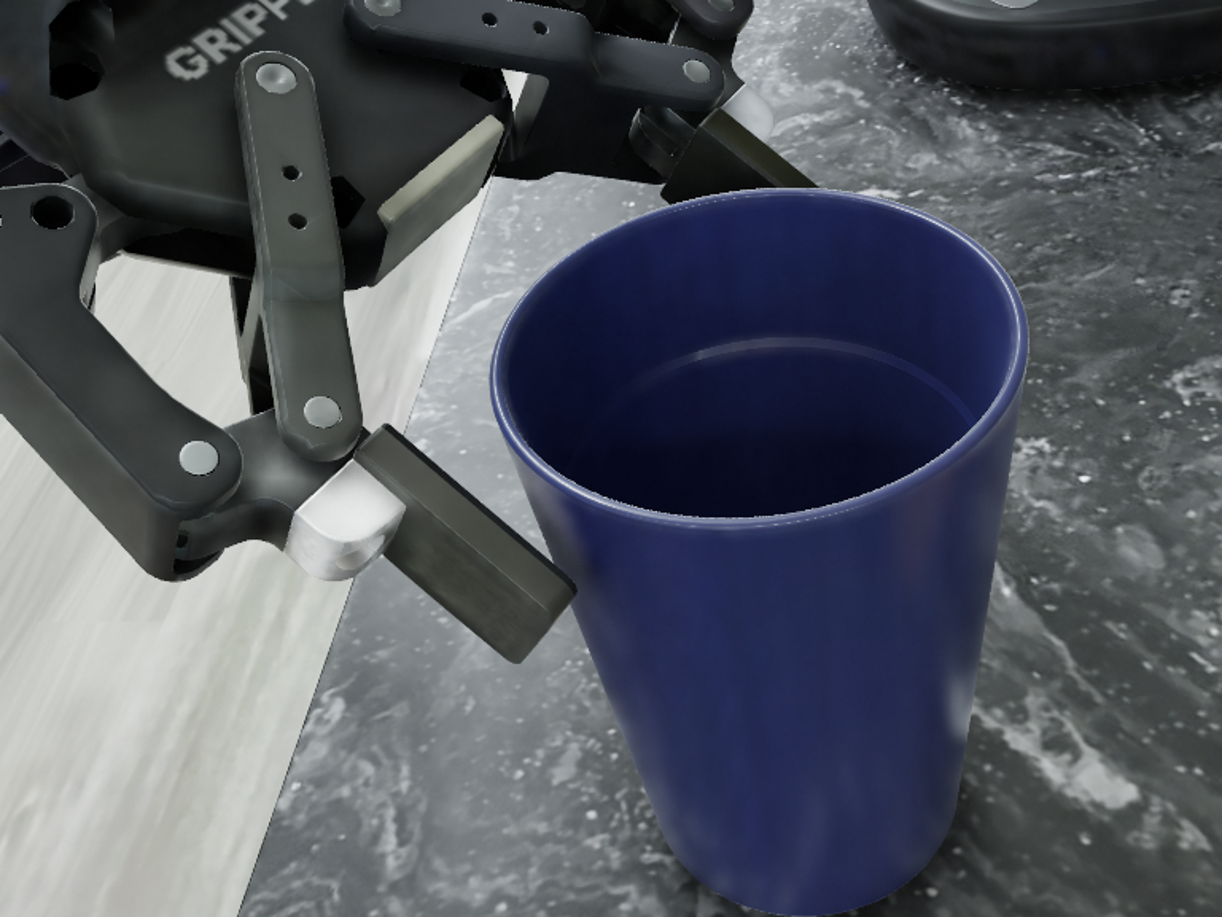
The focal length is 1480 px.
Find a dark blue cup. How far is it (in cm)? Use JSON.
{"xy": [828, 631], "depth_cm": 21.5}
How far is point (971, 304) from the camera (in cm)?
23.9
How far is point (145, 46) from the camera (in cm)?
23.4
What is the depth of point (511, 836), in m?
0.31
